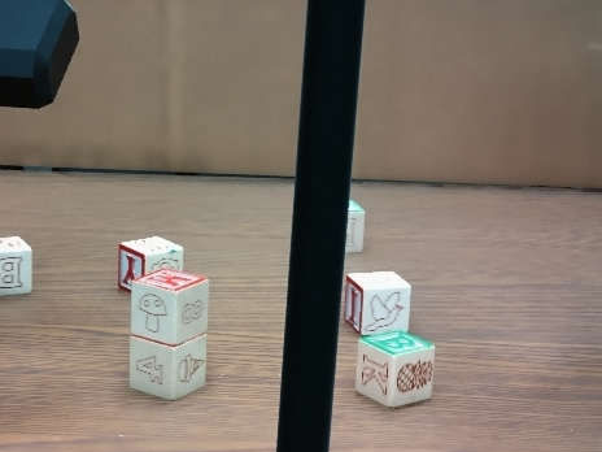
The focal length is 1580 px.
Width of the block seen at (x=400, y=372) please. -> 0.040m
